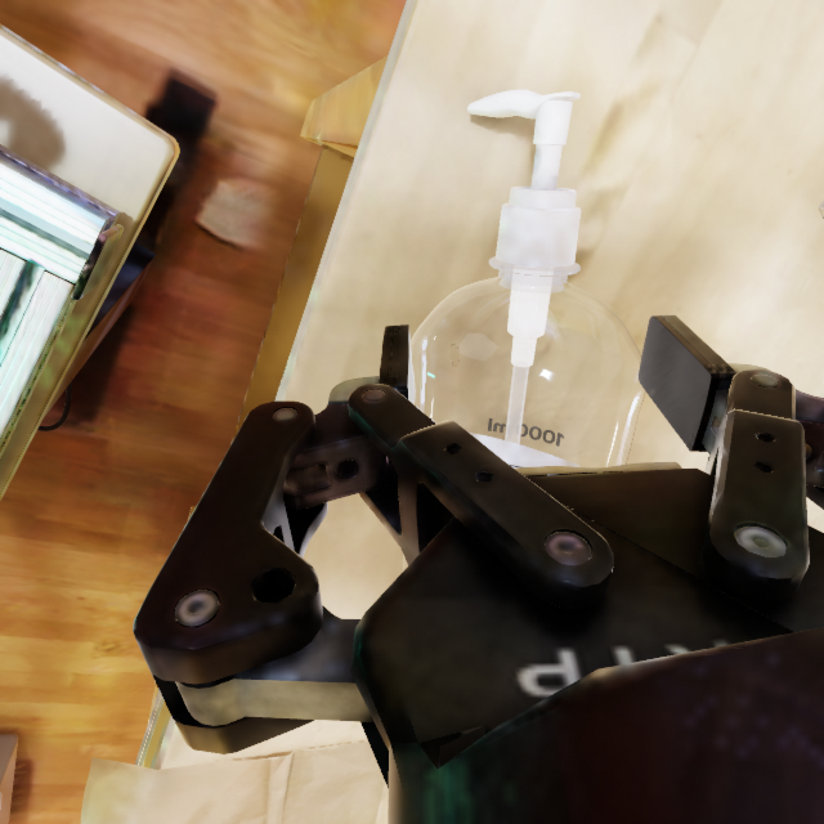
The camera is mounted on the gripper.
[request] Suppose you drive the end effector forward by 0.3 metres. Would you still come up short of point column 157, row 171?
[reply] No.
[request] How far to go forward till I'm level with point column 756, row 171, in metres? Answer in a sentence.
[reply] The gripper's remaining advance to be level with point column 756, row 171 is 0.128 metres.
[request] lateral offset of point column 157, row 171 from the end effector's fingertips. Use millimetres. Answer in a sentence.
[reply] Compared with the fingertips, point column 157, row 171 sits off to the side by 173 millimetres to the left.
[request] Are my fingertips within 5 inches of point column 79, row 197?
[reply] No.
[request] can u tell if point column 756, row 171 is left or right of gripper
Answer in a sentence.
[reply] The lateral correction needed for point column 756, row 171 is to the right.
